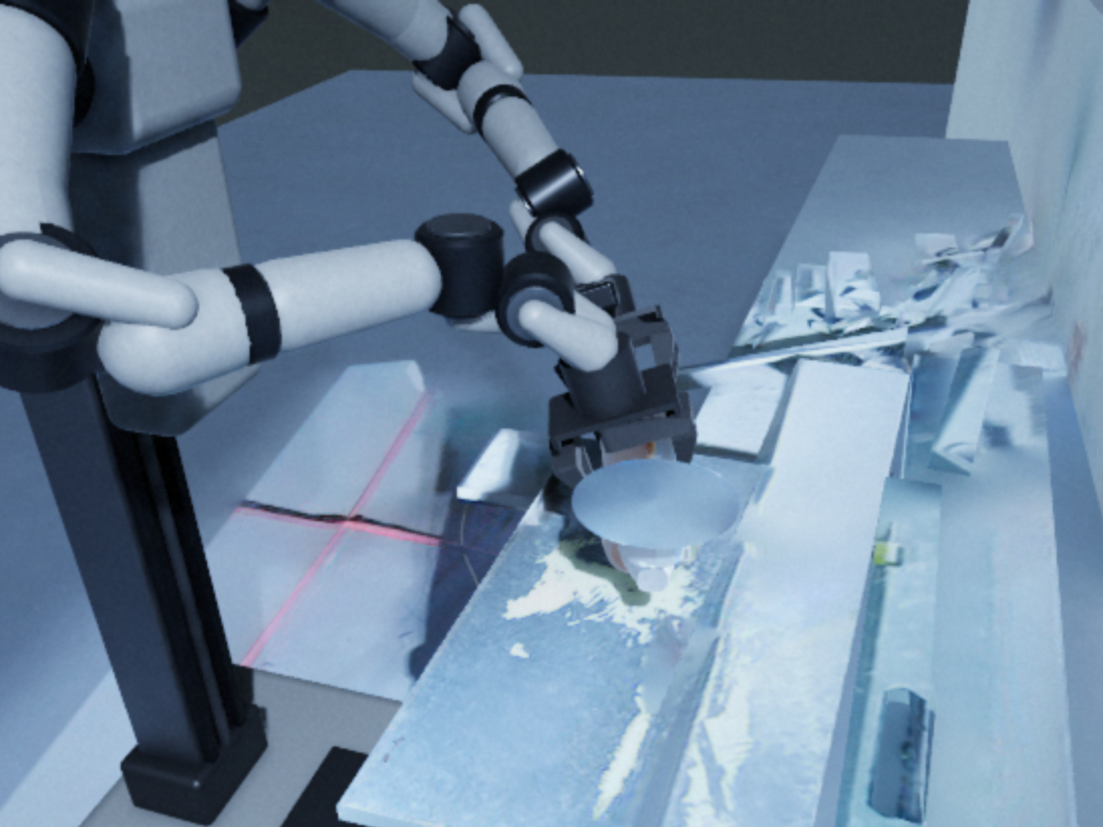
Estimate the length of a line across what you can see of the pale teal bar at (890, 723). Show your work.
Real size ≈ 6.3 cm
Edge pixels: (849, 720), (935, 728)
Size in pixels = √((935 - 849)² + (728 - 720)²) = 86 px
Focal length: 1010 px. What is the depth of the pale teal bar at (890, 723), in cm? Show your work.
Depth = focal length × real size / size in pixels = 1010 × 6.3 / 86 = 74.0 cm
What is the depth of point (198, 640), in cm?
127.6
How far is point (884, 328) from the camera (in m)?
1.346
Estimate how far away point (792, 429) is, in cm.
108.2
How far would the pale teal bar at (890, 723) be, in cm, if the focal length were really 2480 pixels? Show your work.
Depth = focal length × real size / size in pixels = 2480 × 6.3 / 86 = 181.7 cm
